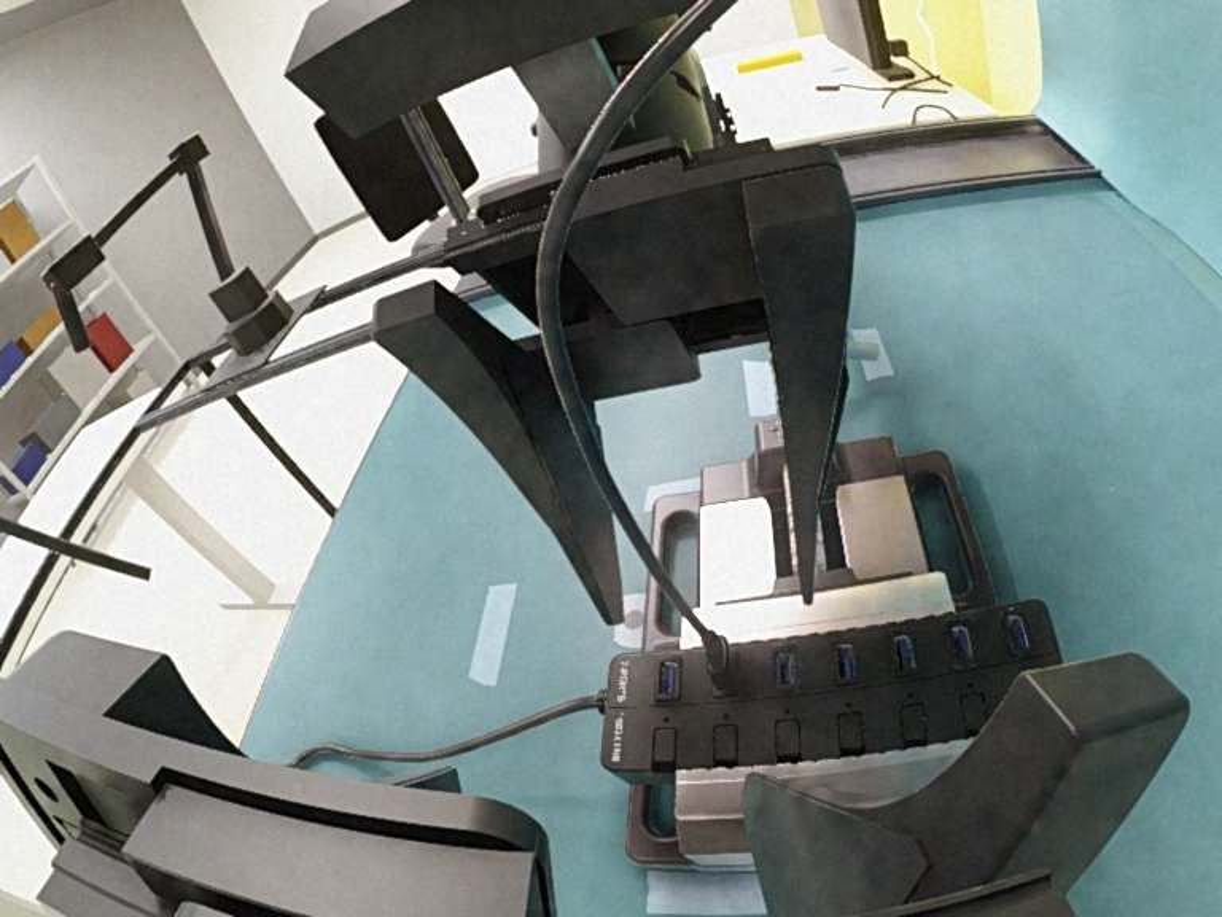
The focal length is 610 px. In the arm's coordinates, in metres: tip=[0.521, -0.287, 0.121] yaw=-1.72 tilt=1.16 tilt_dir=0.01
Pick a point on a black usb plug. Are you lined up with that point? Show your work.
Black usb plug: at (716, 656)
Going straight down, the gripper lands at: (684, 840)
Gap right in the picture: about 0.029 m
Gap up in the picture: about 0.045 m
Picture right, in the arm's axes = (cos(yaw), sin(yaw)) = (cos(-1.72), sin(-1.72)) = (-0.149, -0.989)
Picture up, in the arm's axes = (-sin(yaw), cos(yaw)) = (0.989, -0.149)
Move = gap right * picture right + gap up * picture up = 0.029 * (-0.149, -0.989) + 0.045 * (0.989, -0.149) = (0.040, -0.035) m
Goal = tip + move = (0.521, -0.287) + (0.040, -0.035) = (0.561, -0.322) m
Distance to move = sqrt(0.040^2 + (-0.035)^2) = 0.053 m
Lined up (within 0.02 m)? 0.053 >= 0.02, so no
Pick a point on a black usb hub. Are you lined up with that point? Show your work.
Black usb hub: at (796, 709)
Going straight down, the gripper lands at: (684, 840)
Gap right in the picture: about 0.050 m
Gap up in the picture: about 0.032 m
Picture right, in the arm's axes = (cos(yaw), sin(yaw)) = (cos(-1.72), sin(-1.72)) = (-0.149, -0.989)
Picture up, in the arm's axes = (-sin(yaw), cos(yaw)) = (0.989, -0.149)
Move = gap right * picture right + gap up * picture up = 0.050 * (-0.149, -0.989) + 0.032 * (0.989, -0.149) = (0.024, -0.054) m
Goal = tip + move = (0.521, -0.287) + (0.024, -0.054) = (0.545, -0.341) m
Distance to move = sqrt(0.024^2 + (-0.054)^2) = 0.059 m
Lined up (within 0.02 m)? 0.059 >= 0.02, so no
